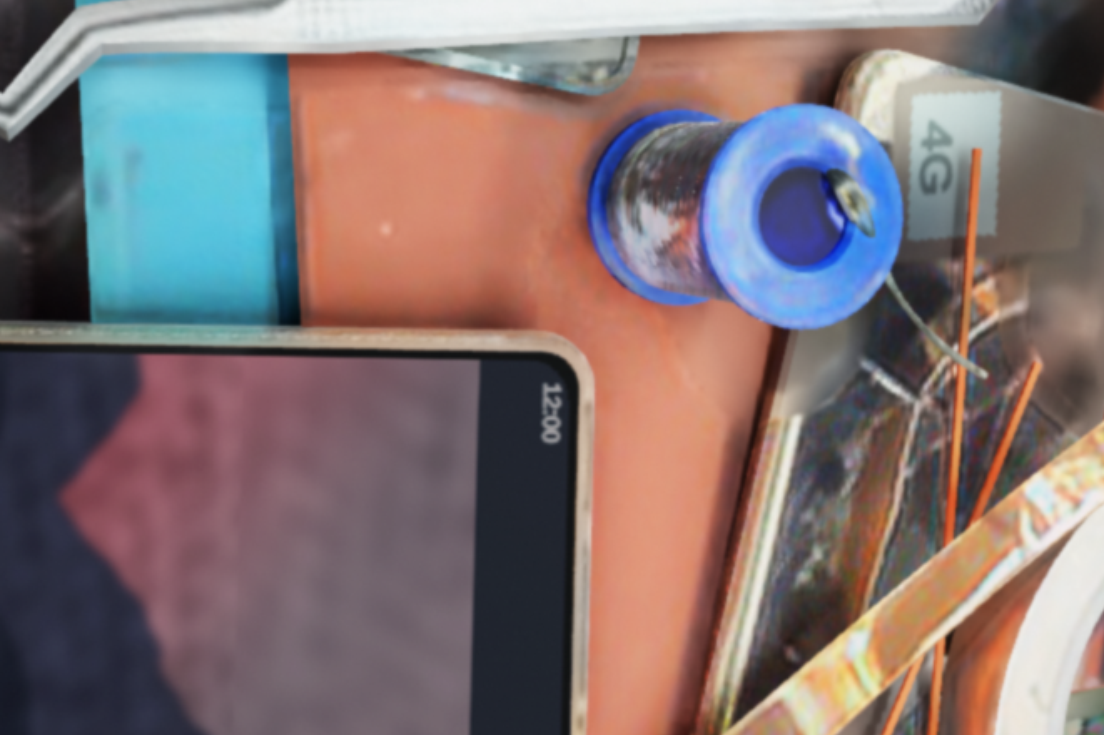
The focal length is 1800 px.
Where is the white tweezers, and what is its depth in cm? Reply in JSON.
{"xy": [336, 10], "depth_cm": 25.4}
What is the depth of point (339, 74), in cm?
26.9
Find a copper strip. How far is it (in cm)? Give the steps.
Location: (886, 637)
Endpoints: (846, 629), (891, 683)
Size in pixels = sqrt((891 - 846)^2 + (683 - 629)^2) = 70 px
Physical size: about 1.1 cm
Depth = focal length * physical size / size in pixels = 1800 * 1.1 / 70 = 28.3 cm
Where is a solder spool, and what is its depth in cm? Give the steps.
Location: (799, 199)
Endpoints: (778, 325), (828, 107)
Size in pixels = sqrt((828 - 778)^2 + (325 - 107)^2) = 224 px
Physical size: about 3.1 cm
Depth = focal length * physical size / size in pixels = 1800 * 3.1 / 224 = 24.9 cm
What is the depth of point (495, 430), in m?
0.263
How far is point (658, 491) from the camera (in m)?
0.287
